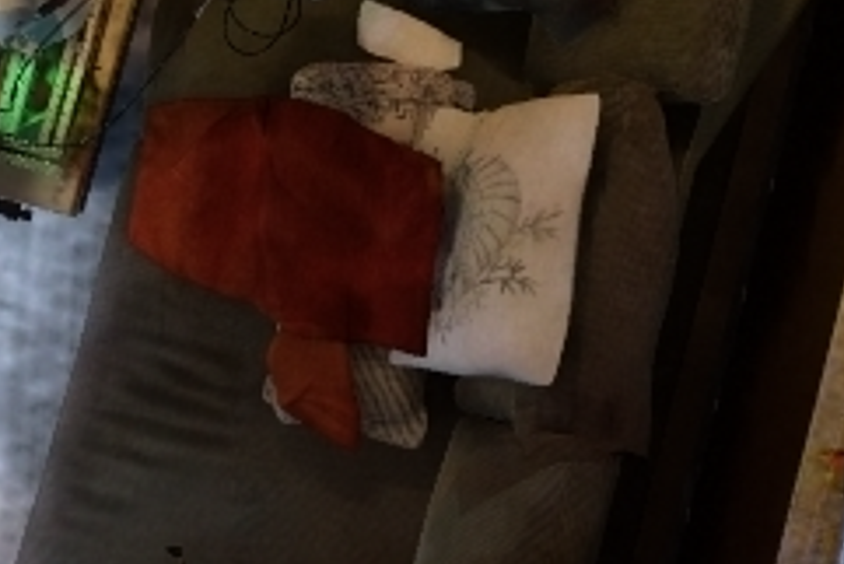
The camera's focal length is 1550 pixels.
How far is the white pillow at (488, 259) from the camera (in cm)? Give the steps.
Physical size ≈ 40.1 cm
Edges: (474, 374), (509, 105)
Size in pixels = √((509 - 474)² + (374 - 105)²) = 271 px
Distance = focal length × physical size / size in pixels = 1550 × 40.1 / 271 = 229.4 cm
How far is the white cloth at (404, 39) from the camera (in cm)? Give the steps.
Physical size ≈ 18.1 cm
Edges: (357, 21), (458, 59)
Size in pixels = √((458 - 357)² + (59 - 21)²) = 108 px
Distance = focal length × physical size / size in pixels = 1550 × 18.1 / 108 = 259.8 cm
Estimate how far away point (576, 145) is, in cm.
215.6
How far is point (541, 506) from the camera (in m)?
2.096
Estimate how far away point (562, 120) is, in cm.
217.7
